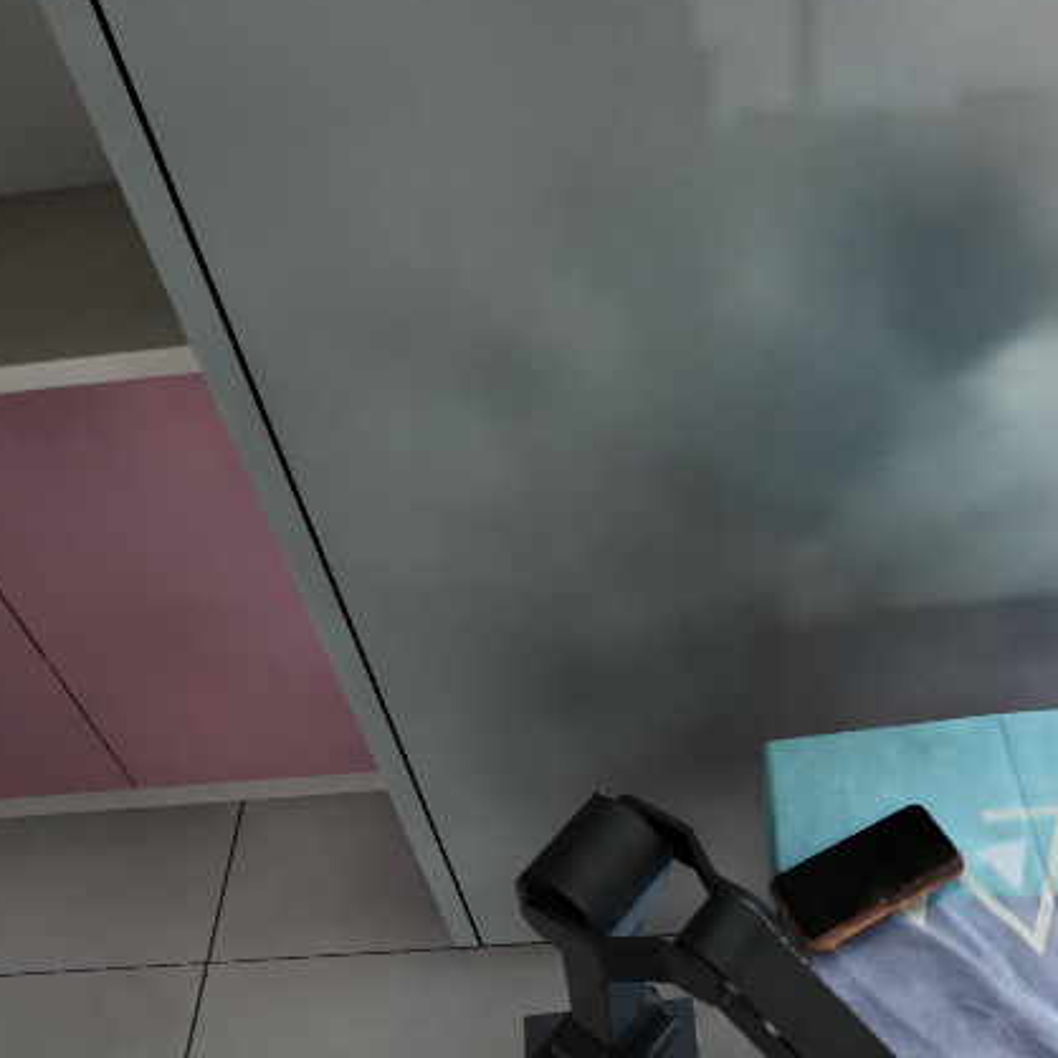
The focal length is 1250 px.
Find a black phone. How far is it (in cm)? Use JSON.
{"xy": [839, 892], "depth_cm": 104.6}
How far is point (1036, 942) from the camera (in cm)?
101.1
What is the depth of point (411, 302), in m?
1.017
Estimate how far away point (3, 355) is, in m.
1.437
